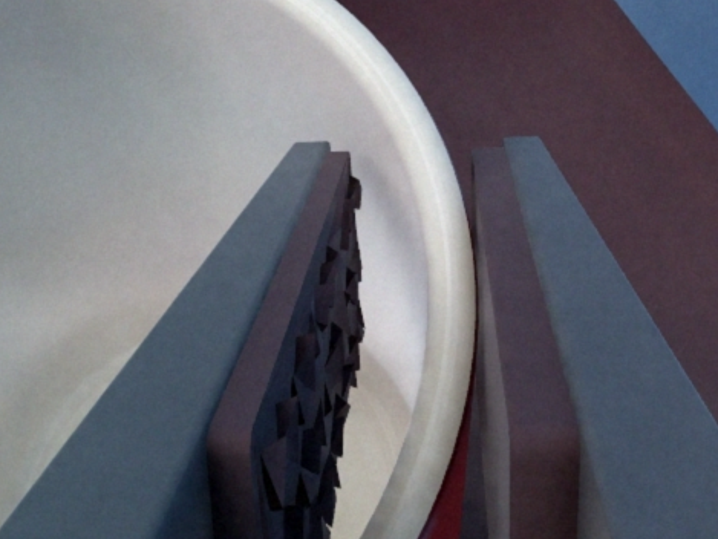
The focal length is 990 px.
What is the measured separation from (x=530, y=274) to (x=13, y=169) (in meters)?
0.085

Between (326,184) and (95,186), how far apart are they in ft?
0.199

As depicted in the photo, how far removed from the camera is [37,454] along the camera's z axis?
0.164 meters

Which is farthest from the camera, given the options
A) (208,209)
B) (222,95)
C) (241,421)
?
(208,209)

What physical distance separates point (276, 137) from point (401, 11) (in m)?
0.118

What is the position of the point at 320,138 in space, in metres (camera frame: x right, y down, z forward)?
(-0.004, -0.014, 0.105)

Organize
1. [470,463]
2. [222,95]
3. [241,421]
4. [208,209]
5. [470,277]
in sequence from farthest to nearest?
[470,463] > [208,209] > [222,95] > [470,277] > [241,421]

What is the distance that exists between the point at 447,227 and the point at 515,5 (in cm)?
15.6

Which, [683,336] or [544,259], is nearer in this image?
[544,259]

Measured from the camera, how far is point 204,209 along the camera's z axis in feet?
0.460

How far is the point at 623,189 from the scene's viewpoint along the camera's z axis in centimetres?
19.9

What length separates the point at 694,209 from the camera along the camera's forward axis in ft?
0.644

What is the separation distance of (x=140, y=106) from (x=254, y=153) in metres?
0.014

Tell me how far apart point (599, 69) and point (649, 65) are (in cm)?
1.1

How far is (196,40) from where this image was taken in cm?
10.3

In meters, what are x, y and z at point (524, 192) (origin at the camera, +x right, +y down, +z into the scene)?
(0.013, -0.006, 0.076)

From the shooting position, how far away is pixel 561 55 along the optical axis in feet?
0.701

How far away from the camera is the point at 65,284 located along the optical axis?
0.151 metres

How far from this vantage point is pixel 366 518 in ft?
0.509

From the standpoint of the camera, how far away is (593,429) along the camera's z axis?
0.042 meters

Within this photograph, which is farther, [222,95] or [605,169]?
[605,169]

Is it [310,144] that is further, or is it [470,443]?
[470,443]

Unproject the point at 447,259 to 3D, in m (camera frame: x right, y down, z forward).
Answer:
(0.007, -0.001, 0.076)
